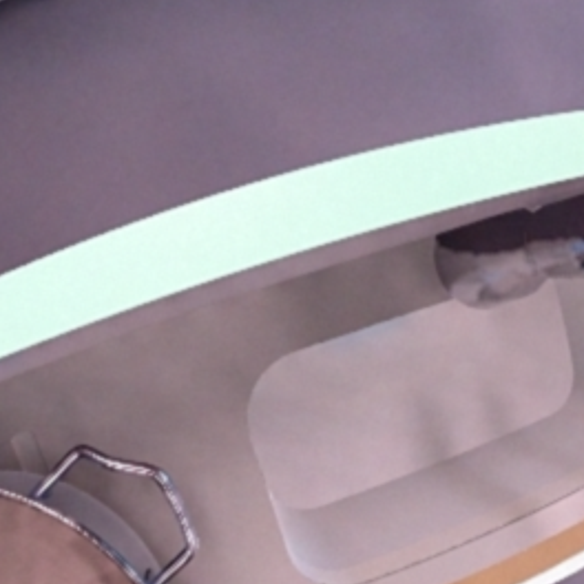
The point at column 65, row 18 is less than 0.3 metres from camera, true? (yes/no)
No

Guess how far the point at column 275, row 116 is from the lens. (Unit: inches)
27.7

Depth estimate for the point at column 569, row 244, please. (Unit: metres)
0.101

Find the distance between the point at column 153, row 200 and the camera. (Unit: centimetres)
67.2

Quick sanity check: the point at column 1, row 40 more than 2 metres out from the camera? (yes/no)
No

